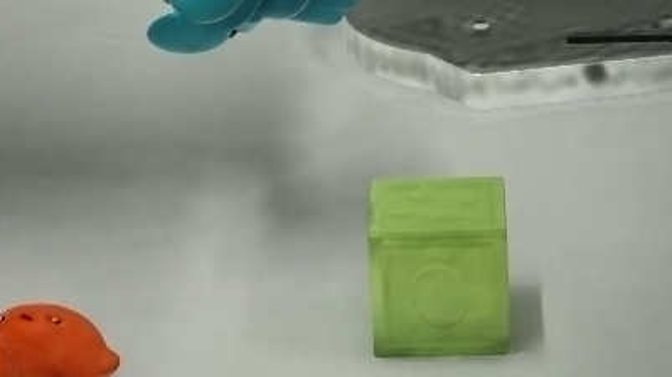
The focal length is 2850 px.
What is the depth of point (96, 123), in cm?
138.2
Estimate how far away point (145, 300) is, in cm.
119.9
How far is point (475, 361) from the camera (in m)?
1.130
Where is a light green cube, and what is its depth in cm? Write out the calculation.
Pixel: (455, 234)
Opposite edges: (435, 178), (441, 356)
Span in pixels = √((441 - 435)² + (356 - 178)²) = 178 px
True span ≈ 7.5 cm
Distance from the camera = focal length · true span / span in pixels = 2850 · 7.5 / 178 = 120.1 cm
